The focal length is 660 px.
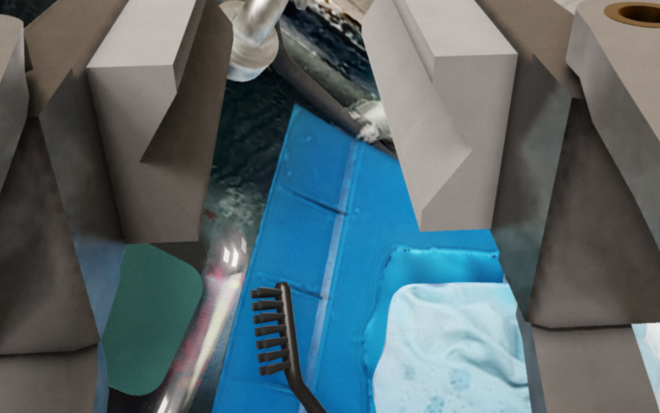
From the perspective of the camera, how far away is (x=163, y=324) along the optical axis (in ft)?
1.95

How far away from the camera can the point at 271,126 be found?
50.9 cm

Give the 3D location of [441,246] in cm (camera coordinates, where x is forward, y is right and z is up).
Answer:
(37.9, 6.4, -2.3)

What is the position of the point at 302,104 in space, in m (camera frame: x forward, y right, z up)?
(0.475, -0.020, 0.073)

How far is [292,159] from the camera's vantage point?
34.2cm

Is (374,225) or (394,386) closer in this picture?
(394,386)

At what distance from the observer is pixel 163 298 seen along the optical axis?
599 millimetres

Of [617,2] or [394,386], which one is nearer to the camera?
[617,2]

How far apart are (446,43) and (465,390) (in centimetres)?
25.4

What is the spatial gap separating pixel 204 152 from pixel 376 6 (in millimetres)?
51

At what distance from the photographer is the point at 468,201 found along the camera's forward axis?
68 millimetres

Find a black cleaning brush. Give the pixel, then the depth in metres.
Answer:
(287, 324), 0.303 metres

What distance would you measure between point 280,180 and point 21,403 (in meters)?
0.28

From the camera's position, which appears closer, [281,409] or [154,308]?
[281,409]

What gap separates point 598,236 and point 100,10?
0.173ft

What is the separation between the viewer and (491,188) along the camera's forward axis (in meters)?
0.07

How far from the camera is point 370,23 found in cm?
11.3

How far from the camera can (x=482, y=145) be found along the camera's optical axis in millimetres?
64
